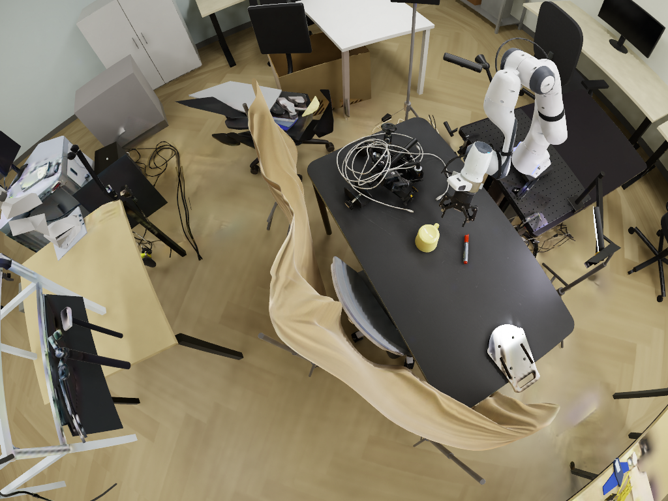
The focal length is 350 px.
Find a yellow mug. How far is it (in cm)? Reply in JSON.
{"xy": [425, 242], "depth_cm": 132.9}
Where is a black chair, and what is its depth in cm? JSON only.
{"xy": [278, 32], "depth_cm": 205.2}
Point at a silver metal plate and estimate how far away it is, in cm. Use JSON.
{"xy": [515, 361], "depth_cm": 117.2}
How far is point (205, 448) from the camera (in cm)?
180.4
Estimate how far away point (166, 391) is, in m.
1.96
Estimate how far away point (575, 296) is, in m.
1.92
